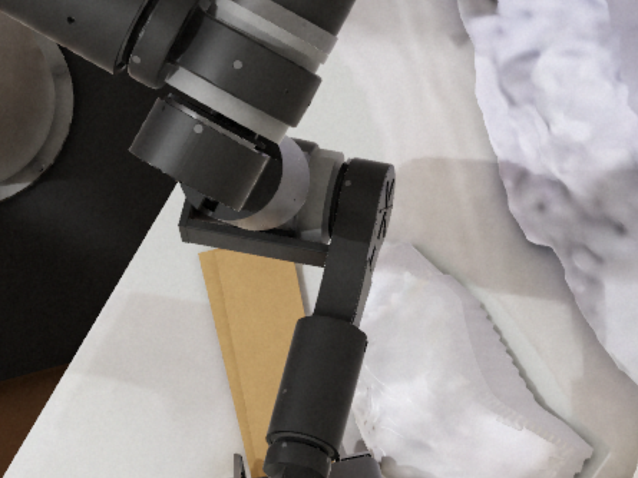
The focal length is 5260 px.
Along the optical axis, what's the offset from the surface at (343,414) to the surface at (19,239)? Use metres. A rough figure will do. 1.0
Along the optical axis, what's the offset from the surface at (96,5) to the surface at (288,338)? Use metres. A rough figure will do. 0.6
Distance of the brown strip located at (221,327) from the lens? Use metres. A rough figure will do. 4.4
The surface at (243,231) is how far from the camera? Use metres. A rough figure will do. 4.2
How far does the camera sit from the surface at (582,23)? Use metres. A rough figure will do. 4.4
